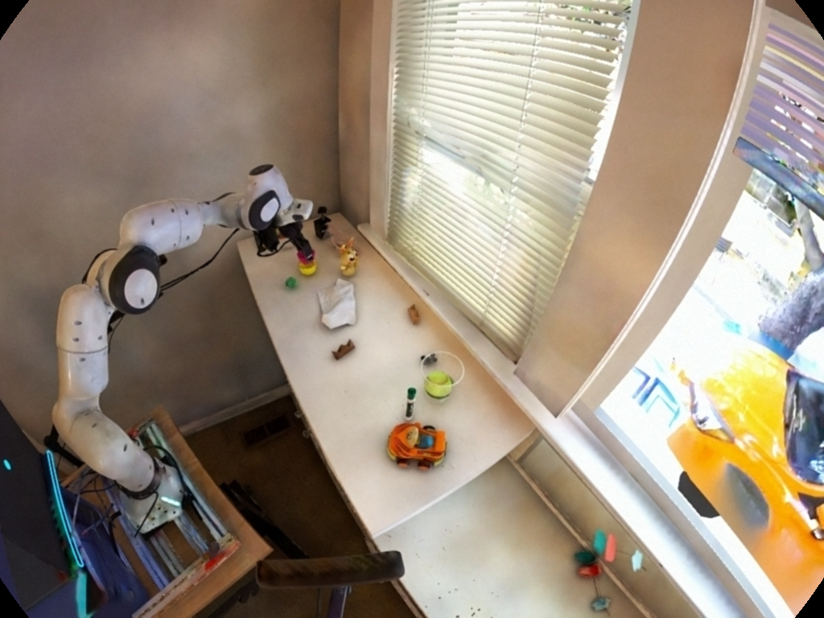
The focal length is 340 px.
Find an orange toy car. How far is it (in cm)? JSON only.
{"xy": [416, 444], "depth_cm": 67.1}
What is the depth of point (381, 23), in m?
0.68
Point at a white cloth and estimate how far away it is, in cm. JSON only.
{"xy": [340, 300], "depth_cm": 97.1}
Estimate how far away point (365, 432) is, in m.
0.72
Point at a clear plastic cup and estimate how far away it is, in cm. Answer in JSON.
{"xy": [446, 364], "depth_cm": 77.7}
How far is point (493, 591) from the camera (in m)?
0.62
